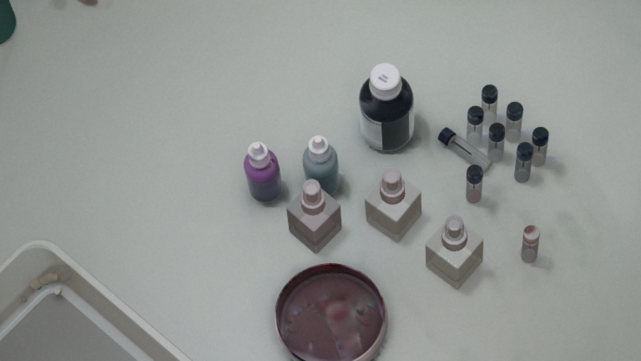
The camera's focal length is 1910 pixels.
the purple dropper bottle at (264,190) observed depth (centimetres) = 170
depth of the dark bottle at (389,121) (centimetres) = 169
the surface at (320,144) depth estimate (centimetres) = 166
